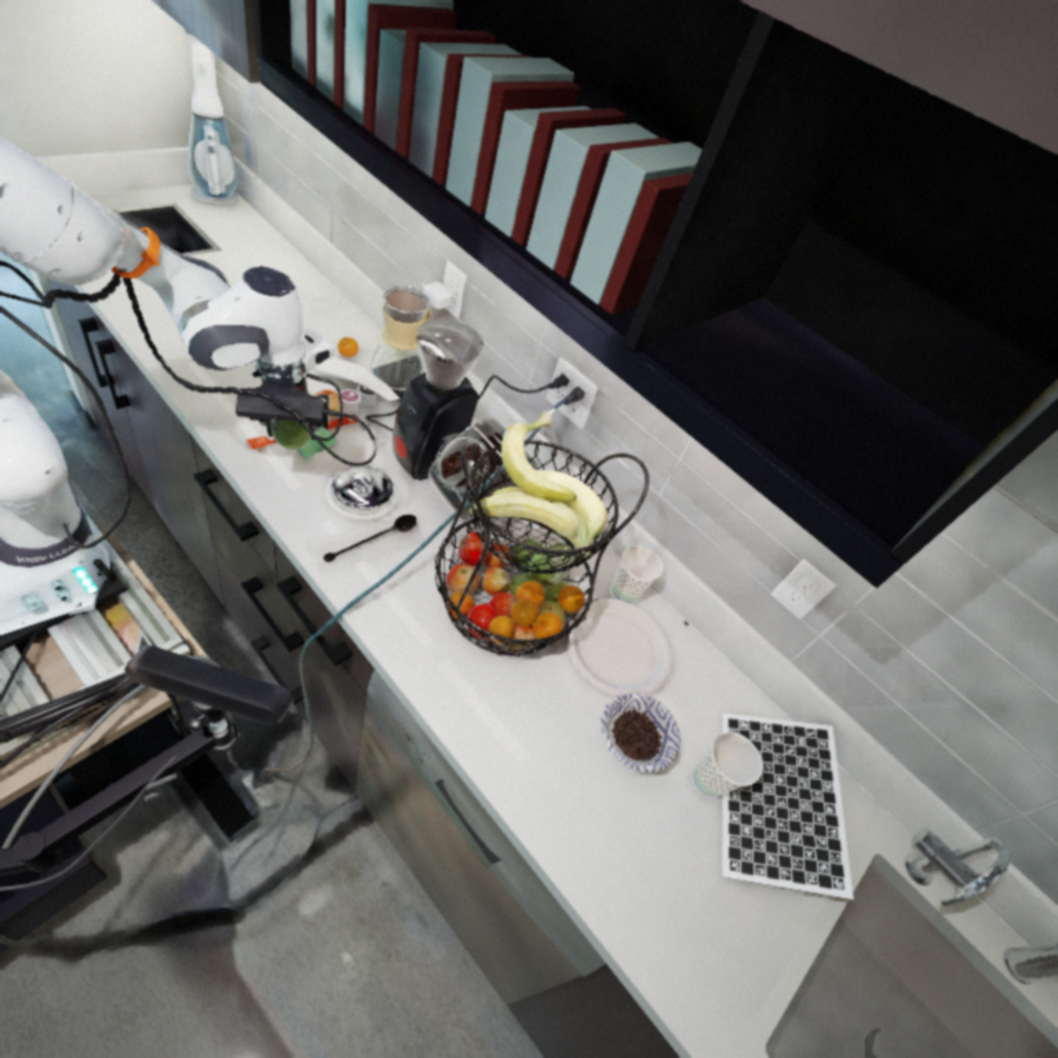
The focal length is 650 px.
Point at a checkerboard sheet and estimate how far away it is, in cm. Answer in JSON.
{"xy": [791, 838], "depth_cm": 109.9}
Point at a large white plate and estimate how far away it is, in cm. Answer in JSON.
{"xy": [634, 648], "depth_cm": 132.4}
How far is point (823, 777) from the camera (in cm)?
116.2
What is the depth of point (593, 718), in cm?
120.4
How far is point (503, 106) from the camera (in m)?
0.84
